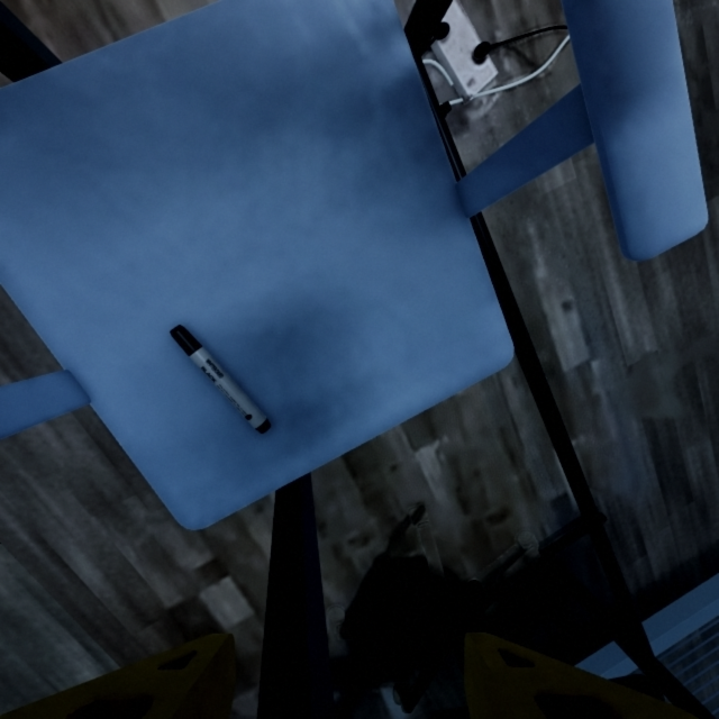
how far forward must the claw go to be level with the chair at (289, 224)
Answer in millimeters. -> 298 millimeters along the approach axis.
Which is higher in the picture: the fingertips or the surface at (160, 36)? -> The surface at (160, 36) is higher in the picture.
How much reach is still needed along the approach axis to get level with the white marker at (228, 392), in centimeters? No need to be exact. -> 29 centimeters forward.
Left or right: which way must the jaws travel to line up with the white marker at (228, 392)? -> Hmm, left.
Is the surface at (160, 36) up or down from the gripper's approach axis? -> You'd move up.
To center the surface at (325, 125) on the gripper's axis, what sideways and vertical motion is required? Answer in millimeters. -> You'd move 32 millimeters to the left and 263 millimeters up.
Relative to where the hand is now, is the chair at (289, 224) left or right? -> The answer is left.
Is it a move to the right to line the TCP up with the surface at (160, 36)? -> no
